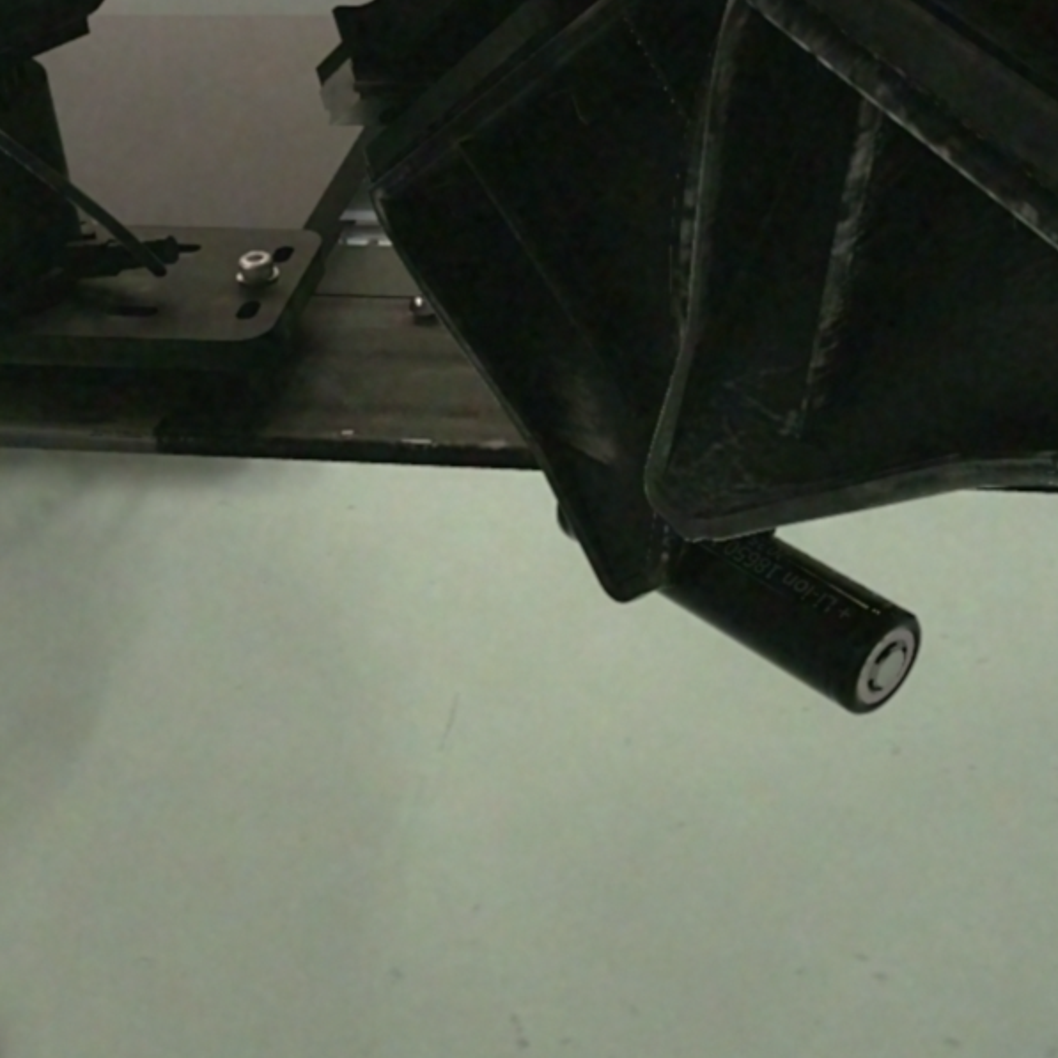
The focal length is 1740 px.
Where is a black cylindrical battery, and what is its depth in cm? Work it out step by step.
Position in the image: (754, 591)
Edges: (765, 660), (825, 563)
Size in pixels = √((825 − 765)² + (660 − 563)²) = 114 px
Real size ≈ 1.8 cm
Distance from the camera = focal length × real size ÷ size in pixels = 1740 × 1.8 ÷ 114 = 27.5 cm
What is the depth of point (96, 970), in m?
0.35
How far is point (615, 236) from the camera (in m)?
0.27
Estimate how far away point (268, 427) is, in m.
0.50
